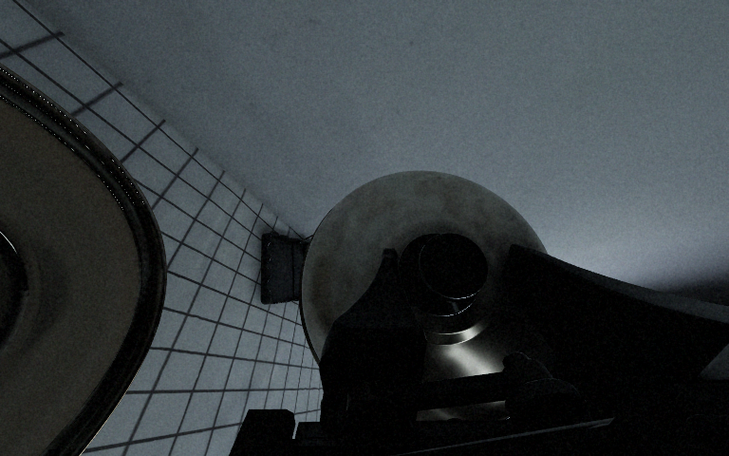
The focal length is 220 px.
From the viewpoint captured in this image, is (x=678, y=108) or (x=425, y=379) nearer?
(x=425, y=379)

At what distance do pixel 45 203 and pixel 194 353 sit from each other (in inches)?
8.52

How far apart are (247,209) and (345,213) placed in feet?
0.996

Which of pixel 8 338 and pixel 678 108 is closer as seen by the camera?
pixel 8 338

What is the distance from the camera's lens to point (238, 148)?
0.333 meters

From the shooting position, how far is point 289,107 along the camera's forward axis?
0.923 ft

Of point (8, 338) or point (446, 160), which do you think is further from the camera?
point (446, 160)

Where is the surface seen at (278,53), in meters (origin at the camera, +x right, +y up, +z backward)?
(-0.091, 0.184, -0.232)

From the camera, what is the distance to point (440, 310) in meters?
0.136

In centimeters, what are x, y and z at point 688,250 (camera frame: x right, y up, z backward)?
(101.1, -7.0, -68.3)

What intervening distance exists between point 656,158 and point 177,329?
75.5cm

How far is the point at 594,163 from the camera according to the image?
0.372 m

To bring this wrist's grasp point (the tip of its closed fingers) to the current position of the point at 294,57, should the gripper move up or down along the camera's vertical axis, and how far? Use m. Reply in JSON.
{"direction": "up", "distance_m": 0.200}

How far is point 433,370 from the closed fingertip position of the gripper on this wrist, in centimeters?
7.0

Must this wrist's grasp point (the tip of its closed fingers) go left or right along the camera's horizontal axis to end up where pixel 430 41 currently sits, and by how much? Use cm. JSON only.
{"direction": "right", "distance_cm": 2.2}

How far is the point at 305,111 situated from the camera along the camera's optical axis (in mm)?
286

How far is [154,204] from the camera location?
0.265 m

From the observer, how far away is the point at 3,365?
0.501 feet

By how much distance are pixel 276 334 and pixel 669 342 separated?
47.5 centimetres

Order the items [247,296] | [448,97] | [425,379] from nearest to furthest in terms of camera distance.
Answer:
[425,379]
[448,97]
[247,296]

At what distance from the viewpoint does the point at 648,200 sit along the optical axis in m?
0.463

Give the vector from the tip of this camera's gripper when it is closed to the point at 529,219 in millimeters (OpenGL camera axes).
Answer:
(343, 37, -398)

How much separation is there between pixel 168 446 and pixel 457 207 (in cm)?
38.5

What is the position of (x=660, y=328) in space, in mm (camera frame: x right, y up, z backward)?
(76, -26, -56)

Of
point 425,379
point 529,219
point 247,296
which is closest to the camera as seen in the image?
point 425,379

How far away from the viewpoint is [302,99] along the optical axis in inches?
10.73

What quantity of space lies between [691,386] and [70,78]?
0.412m
